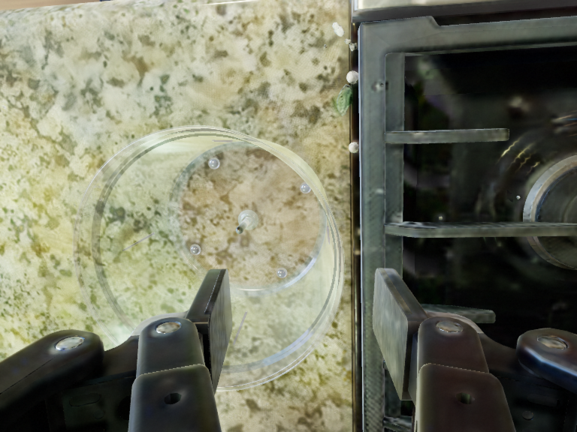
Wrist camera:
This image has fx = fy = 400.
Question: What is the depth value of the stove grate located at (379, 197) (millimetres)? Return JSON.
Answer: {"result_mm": 260}

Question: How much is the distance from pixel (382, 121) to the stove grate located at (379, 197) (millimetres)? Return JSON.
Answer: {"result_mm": 48}

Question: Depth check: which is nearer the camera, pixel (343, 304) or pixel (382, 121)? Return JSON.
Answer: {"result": "pixel (382, 121)"}

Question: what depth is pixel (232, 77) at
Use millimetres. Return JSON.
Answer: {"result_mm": 277}

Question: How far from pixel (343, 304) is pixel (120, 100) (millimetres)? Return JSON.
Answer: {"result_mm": 222}

